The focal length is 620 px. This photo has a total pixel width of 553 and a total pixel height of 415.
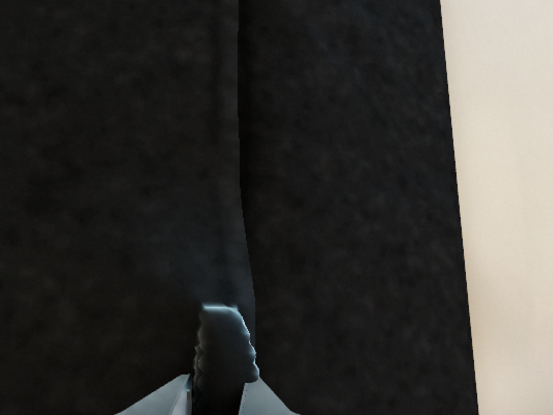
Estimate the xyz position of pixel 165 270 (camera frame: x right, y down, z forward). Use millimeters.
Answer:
(-23, 13, 126)

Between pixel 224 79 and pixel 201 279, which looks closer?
pixel 201 279

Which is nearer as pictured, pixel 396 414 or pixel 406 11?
pixel 396 414

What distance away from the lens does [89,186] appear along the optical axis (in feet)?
0.443

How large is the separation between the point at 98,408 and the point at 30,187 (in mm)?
49

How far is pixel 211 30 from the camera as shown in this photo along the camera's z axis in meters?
0.153

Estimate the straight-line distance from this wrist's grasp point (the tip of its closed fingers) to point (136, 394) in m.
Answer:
0.017

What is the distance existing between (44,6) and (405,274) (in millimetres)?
116

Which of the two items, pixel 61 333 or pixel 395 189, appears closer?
pixel 61 333

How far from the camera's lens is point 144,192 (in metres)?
0.136

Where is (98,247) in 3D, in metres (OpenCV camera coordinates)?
(-0.038, 0.008, 0.130)

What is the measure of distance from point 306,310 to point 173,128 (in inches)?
2.20

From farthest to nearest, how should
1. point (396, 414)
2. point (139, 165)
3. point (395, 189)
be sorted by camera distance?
point (395, 189)
point (396, 414)
point (139, 165)

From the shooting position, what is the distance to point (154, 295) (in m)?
0.123

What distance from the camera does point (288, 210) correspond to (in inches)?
6.39

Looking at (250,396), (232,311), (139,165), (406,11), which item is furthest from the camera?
(406,11)

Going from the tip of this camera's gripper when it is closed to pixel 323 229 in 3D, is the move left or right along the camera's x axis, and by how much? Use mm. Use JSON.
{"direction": "right", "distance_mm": 22}

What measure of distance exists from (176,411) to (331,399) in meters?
0.071

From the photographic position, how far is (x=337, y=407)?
153 mm

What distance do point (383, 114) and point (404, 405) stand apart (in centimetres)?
8.3

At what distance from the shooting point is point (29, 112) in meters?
0.137

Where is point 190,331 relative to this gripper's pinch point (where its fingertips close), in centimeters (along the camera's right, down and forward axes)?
(-0.6, -1.1, 0.2)

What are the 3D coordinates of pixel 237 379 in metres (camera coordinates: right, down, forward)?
(-0.007, 0.029, 0.103)

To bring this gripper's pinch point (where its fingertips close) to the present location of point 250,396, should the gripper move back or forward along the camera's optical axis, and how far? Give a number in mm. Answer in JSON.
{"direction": "back", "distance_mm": 22}

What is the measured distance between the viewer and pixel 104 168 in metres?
0.137

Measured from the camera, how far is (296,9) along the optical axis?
18.1 cm

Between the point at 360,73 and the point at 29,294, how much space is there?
4.48 inches
